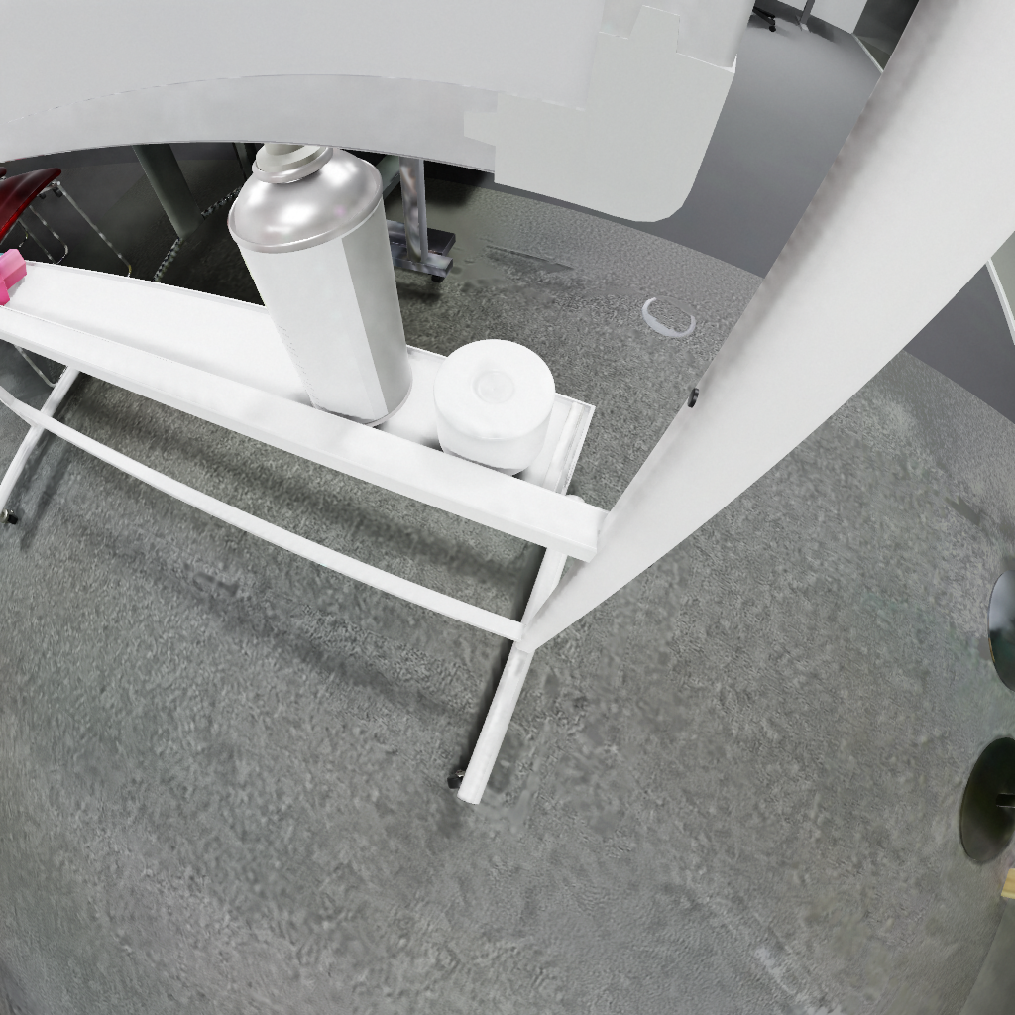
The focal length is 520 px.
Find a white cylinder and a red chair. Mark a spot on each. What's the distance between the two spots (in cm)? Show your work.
White cylinder: at (509, 402), depth ≈ 25.6 cm
Red chair: at (22, 195), depth ≈ 74.0 cm
Offset in the image plane ≈ 147.7 cm
Depth offset = 74.0 − 25.6 = 48.4 cm
Total distance = √(offset in the image plane² + depth offset²) = √(147.7² + 48.4²) = 155.4 cm
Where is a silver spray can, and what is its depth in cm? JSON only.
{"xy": [322, 295], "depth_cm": 19.3}
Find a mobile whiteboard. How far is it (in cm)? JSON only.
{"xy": [841, 307], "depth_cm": 7.6}
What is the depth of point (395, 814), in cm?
78.5
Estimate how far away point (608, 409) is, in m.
1.073
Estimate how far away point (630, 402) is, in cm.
108.2
